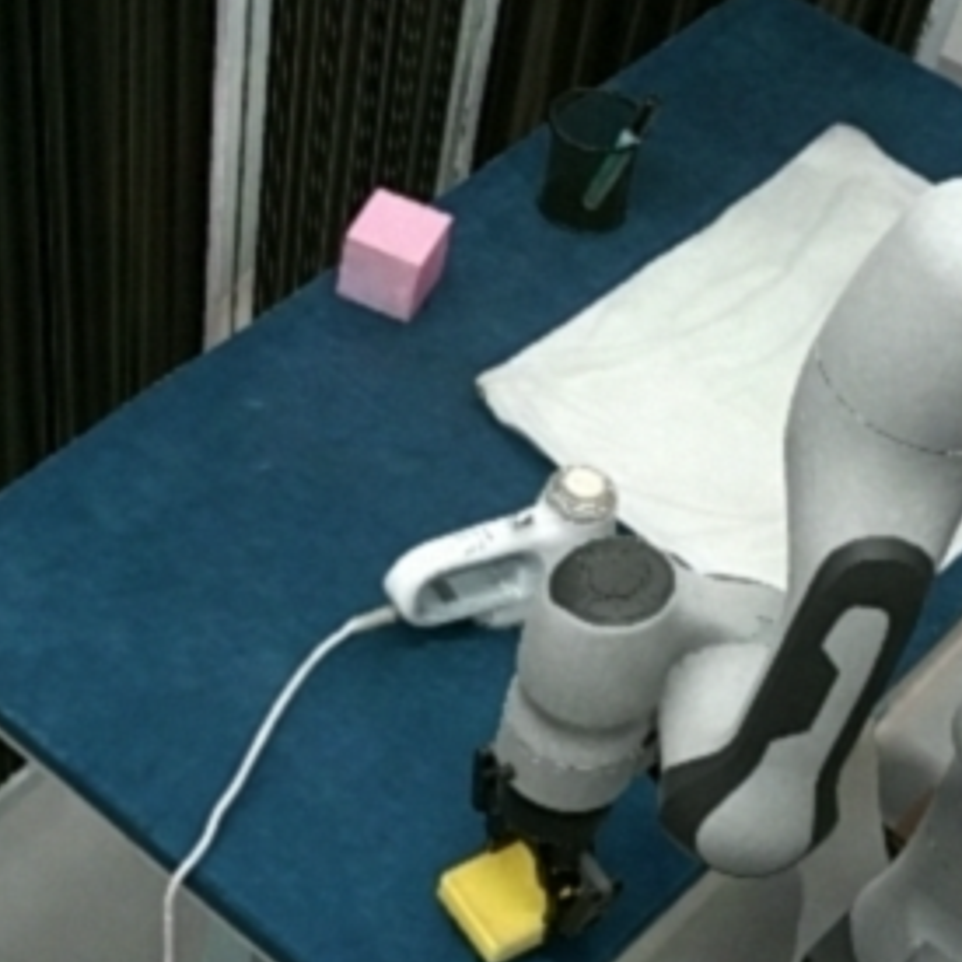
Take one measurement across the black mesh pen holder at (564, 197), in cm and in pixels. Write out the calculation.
Actual span ~ 13.0 cm
Opposite edges: (584, 234), (602, 88)
Apparent span = sqrt((602 - 584)**2 + (234 - 88)**2) = 147 px
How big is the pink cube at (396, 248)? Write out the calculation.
Actual span ~ 9.4 cm
Opposite edges: (374, 307), (414, 203)
Apparent span = sqrt((414 - 374)**2 + (307 - 203)**2) = 111 px
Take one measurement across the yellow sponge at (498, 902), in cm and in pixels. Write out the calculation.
Actual span ~ 7.2 cm
Opposite edges: (476, 857), (523, 951)
Apparent span = sqrt((523 - 476)**2 + (951 - 857)**2) = 105 px
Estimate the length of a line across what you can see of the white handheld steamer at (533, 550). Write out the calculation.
Actual span ~ 18.0 cm
Opposite edges: (409, 619), (618, 504)
Apparent span = sqrt((618 - 409)**2 + (619 - 504)**2) = 239 px
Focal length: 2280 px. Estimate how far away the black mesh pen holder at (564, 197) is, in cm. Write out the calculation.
Distance = focal length * actual span / apparent span = 2280 * 13.0 / 147 = 201.6 cm
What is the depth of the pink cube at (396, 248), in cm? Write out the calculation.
Distance = focal length * actual span / apparent span = 2280 * 9.4 / 111 = 193.1 cm
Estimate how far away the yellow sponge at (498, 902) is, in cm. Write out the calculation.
Distance = focal length * actual span / apparent span = 2280 * 7.2 / 105 = 156.3 cm
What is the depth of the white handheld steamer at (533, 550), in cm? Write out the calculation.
Distance = focal length * actual span / apparent span = 2280 * 18.0 / 239 = 171.7 cm
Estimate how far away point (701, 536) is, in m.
1.806
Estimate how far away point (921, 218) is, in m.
1.088
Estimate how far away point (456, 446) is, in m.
1.874
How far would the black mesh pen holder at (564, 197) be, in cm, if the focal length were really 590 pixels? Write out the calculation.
Distance = focal length * actual span / apparent span = 590 * 13.0 / 147 = 52.2 cm
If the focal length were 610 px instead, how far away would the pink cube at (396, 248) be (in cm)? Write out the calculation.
Distance = focal length * actual span / apparent span = 610 * 9.4 / 111 = 51.7 cm
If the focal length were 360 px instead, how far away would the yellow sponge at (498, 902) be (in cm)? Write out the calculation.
Distance = focal length * actual span / apparent span = 360 * 7.2 / 105 = 24.7 cm
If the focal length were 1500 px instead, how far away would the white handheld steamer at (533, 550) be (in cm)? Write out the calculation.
Distance = focal length * actual span / apparent span = 1500 * 18.0 / 239 = 113.0 cm
